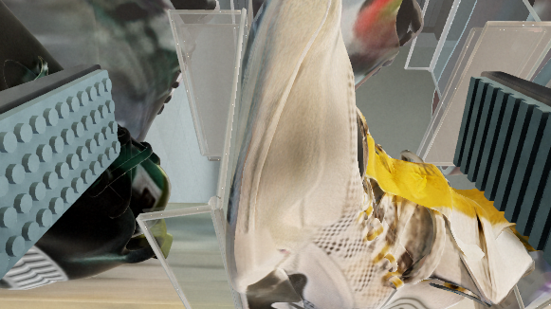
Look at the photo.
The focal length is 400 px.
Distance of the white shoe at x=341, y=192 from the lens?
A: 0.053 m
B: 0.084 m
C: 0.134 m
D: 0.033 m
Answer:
C
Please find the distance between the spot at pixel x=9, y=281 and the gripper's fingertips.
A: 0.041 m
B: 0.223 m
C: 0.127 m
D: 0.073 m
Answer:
B
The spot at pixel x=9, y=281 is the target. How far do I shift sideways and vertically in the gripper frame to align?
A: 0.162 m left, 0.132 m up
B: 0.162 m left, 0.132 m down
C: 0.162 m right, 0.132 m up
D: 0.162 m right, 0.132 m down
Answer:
B
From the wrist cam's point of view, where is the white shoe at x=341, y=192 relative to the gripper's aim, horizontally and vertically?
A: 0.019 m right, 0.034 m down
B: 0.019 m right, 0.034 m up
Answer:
A
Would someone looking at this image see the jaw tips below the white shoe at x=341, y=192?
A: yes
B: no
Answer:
B
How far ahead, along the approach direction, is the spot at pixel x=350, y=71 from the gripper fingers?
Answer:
0.019 m
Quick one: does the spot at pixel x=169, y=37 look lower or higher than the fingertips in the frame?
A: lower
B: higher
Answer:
B
